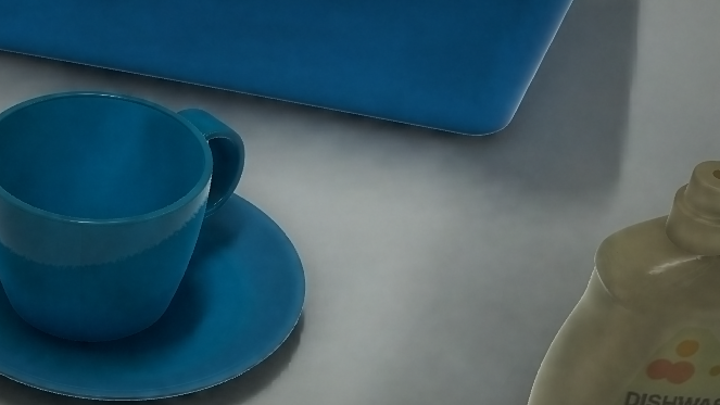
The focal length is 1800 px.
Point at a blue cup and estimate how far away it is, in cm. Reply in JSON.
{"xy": [110, 193], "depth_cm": 47.9}
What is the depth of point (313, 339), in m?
0.469
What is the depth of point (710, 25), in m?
0.630
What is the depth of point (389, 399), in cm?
45.4
